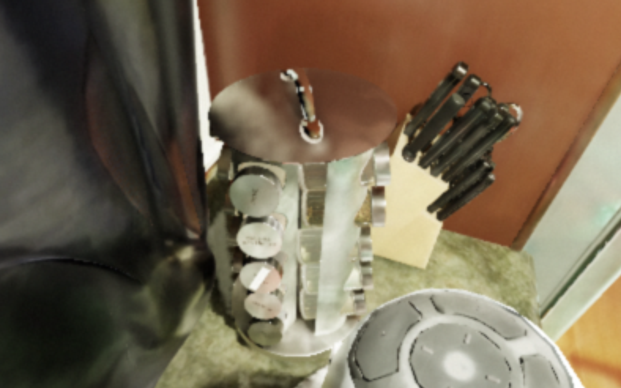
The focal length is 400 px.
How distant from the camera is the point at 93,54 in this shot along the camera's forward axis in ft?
1.407

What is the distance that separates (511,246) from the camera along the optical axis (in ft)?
2.310

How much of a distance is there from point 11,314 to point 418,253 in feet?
1.716

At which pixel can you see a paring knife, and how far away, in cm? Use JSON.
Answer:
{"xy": [446, 175], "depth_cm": 53.1}

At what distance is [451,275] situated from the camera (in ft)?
2.149

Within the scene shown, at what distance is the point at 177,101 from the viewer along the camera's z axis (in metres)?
0.401

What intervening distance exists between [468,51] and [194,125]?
37.1 cm

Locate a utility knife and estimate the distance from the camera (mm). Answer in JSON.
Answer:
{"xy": [464, 144], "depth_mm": 488}

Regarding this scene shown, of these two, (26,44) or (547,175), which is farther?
(547,175)

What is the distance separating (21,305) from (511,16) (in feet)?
2.079

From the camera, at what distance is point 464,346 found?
0.132 meters

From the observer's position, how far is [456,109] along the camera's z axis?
46.9cm

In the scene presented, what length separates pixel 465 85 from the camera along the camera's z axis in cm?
47.8

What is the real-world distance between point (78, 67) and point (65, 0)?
61mm

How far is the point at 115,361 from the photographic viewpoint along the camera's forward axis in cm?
45.9

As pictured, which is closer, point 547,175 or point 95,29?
point 95,29

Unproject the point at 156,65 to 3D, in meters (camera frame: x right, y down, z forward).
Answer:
(-0.149, -0.125, 0.395)

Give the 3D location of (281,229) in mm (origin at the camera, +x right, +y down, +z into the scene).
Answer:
(-27, 34, 377)

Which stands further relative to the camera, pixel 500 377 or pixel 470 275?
pixel 470 275
